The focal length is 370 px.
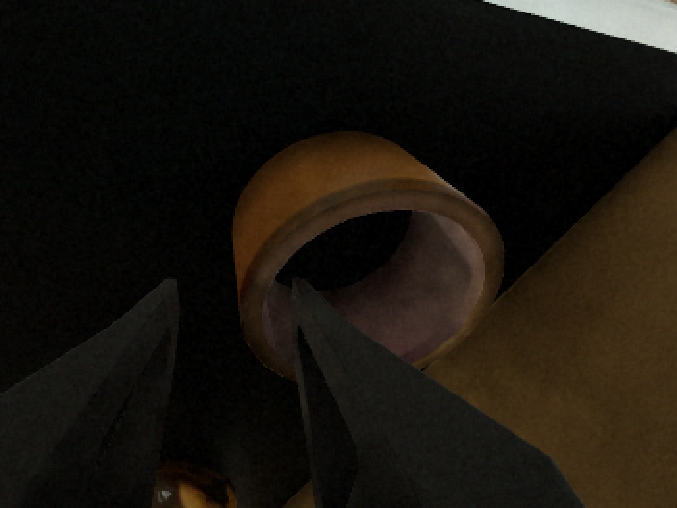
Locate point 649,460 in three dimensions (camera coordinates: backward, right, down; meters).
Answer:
(-0.158, 0.095, 0.066)

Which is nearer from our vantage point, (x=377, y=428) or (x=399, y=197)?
(x=377, y=428)

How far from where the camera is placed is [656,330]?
16.6 centimetres

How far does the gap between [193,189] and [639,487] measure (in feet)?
0.601

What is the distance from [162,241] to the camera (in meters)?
0.136

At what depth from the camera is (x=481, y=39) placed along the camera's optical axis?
13.3 centimetres

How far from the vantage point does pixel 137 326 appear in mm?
71

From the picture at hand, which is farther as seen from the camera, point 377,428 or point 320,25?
point 320,25

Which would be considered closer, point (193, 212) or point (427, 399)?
point (427, 399)

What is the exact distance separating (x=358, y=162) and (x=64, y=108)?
96mm

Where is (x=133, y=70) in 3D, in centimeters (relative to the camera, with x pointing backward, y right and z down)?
(-9.9, -6.6, -5.9)

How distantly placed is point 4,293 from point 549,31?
22.8 cm

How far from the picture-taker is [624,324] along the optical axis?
0.174 m

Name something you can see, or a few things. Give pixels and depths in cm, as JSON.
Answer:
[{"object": "brown packing tape roll", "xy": [452, 285], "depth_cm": 14.5}]

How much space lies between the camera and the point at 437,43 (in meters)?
0.128

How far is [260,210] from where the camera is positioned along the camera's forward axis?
0.113 meters

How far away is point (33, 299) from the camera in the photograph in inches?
5.18

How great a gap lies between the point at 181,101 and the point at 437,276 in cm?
11.2
